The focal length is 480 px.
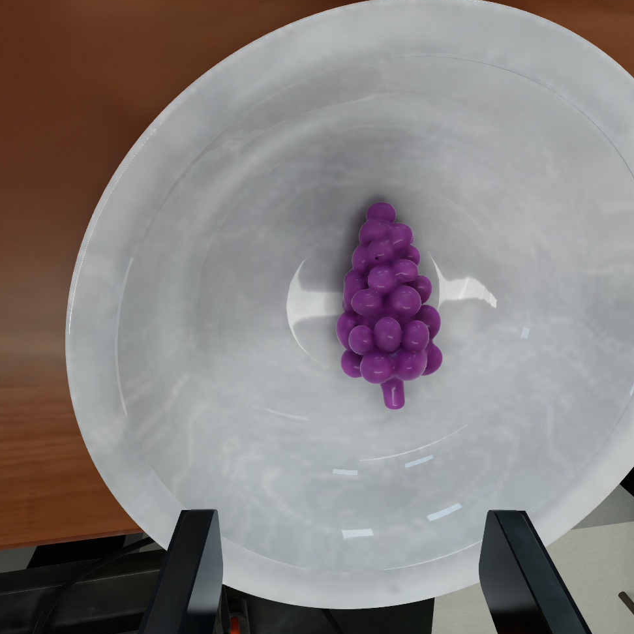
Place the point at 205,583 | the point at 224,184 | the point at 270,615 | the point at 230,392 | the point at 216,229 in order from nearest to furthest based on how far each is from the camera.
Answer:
the point at 205,583, the point at 224,184, the point at 216,229, the point at 230,392, the point at 270,615

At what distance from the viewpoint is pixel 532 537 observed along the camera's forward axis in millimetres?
96

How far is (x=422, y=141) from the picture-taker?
0.179 meters

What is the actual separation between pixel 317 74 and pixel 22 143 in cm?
12.1

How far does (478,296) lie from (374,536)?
11.4 centimetres

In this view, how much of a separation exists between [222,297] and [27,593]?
25.7cm

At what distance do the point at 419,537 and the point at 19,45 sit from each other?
0.786 feet

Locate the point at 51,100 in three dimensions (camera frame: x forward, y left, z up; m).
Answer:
(0.174, 0.097, 0.079)

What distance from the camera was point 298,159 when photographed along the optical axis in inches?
6.92

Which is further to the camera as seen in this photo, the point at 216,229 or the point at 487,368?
the point at 487,368

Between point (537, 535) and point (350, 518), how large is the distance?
119mm

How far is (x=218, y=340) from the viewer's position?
0.657ft

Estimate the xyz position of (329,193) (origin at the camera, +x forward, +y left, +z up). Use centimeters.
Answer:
(19.2, -0.5, 5.0)

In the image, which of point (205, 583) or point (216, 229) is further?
point (216, 229)

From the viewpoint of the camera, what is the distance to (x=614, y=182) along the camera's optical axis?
0.507 feet

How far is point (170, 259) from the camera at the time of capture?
153 mm

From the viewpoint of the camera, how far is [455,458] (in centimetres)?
22.0

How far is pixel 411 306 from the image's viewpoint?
0.603 ft

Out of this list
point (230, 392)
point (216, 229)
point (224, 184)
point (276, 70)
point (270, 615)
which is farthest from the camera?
point (270, 615)

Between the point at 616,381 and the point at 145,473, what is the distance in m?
0.175

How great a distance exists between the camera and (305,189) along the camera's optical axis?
7.42 inches

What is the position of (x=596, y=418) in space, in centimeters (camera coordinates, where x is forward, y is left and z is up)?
(19.0, -11.0, -4.0)
